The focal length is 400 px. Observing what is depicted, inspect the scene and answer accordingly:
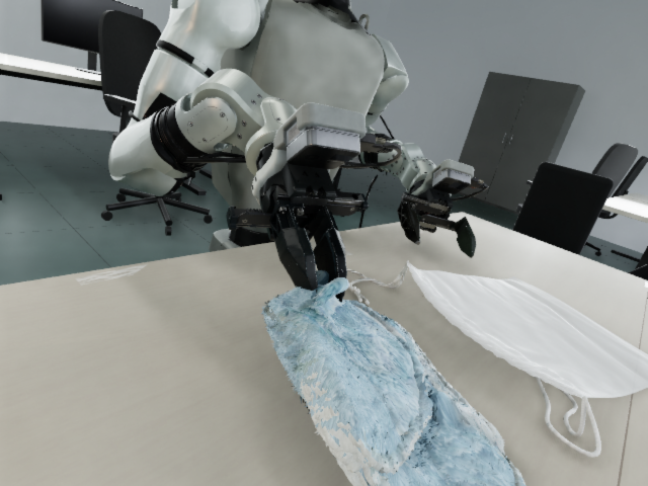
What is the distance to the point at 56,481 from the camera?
18.2 centimetres

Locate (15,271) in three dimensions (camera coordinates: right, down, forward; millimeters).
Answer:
(-1264, 118, 1647)

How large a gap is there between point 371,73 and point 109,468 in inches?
20.58

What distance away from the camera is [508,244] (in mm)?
795

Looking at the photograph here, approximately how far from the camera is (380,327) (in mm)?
284

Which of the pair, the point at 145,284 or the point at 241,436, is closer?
the point at 241,436

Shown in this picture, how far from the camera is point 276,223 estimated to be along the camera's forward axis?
0.30 metres

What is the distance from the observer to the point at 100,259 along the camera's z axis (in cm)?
189.6

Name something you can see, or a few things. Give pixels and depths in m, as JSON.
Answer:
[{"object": "blue towel", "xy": [384, 430], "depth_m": 0.184}]

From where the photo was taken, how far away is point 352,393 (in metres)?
0.18

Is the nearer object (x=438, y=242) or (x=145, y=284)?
(x=145, y=284)

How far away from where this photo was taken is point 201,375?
26.6cm

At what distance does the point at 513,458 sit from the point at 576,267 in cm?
60.6

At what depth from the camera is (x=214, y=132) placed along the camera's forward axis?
0.36 m

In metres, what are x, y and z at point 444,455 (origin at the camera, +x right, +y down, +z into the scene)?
(0.065, 0.113, 0.214)

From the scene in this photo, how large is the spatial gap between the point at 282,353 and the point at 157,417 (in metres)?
0.08
